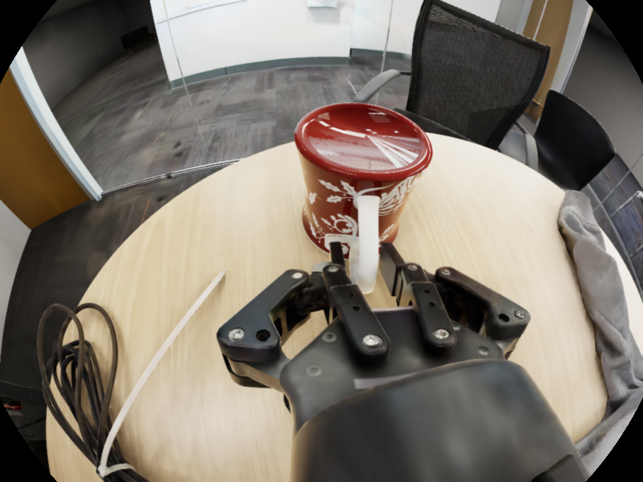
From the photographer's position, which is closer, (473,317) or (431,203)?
(473,317)

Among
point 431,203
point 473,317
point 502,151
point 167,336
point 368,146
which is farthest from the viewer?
point 502,151

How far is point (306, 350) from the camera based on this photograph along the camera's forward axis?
7.9 centimetres

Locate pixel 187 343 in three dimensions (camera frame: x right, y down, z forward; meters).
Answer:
(-0.105, 0.080, 0.162)

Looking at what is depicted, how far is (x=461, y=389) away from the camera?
34 millimetres

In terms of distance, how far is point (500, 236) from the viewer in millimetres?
219

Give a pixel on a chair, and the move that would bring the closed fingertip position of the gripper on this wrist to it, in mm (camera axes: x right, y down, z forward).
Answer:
(475, 67), offset (497, -602, 405)

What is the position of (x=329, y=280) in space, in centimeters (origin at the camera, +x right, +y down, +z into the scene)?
(0.4, 1.9, 11.6)

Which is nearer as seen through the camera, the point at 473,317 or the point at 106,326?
the point at 473,317

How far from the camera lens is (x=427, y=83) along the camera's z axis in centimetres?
71.5

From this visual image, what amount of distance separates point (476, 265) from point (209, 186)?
28.7 cm

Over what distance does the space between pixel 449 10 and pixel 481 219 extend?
0.839 meters

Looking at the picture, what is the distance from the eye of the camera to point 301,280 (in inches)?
4.56

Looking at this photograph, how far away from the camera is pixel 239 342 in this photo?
0.077 m

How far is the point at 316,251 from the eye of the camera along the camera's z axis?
8.16 inches

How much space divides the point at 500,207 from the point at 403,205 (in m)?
0.177

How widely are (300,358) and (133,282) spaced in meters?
0.205

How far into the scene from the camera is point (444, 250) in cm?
21.0
